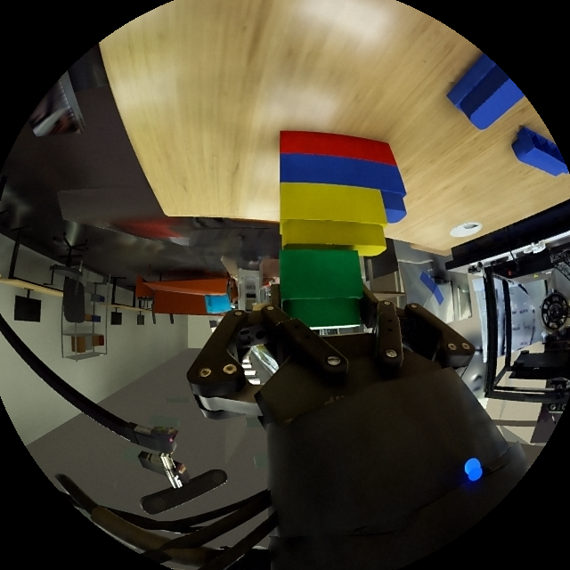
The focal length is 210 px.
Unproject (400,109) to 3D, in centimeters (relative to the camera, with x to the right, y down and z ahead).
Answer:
(11.5, -17.4, 13.6)

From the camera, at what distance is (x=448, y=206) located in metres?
0.295

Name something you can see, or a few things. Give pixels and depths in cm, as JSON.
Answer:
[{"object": "wide blue toy brick", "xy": [346, 166], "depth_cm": 17.5}, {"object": "red toy brick", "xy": [295, 145], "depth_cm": 17.8}, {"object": "large green toy brick", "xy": [328, 301], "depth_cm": 15.0}]

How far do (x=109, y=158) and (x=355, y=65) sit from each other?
5.077ft

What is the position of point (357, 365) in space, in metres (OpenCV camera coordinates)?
(0.030, 0.034, 0.080)

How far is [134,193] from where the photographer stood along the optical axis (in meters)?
1.293

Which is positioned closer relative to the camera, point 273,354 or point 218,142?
point 273,354

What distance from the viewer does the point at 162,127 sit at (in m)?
0.153

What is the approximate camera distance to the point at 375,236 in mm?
164

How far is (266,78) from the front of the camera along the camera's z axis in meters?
0.118

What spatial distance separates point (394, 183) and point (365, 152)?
4.5 centimetres

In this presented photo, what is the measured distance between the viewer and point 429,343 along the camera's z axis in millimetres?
104

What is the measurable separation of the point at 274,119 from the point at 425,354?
238 mm

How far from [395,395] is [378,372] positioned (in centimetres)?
4.2

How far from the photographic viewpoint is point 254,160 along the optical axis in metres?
0.230

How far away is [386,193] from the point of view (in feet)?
0.567

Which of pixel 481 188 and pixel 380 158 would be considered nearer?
pixel 380 158

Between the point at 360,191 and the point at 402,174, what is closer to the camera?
the point at 360,191
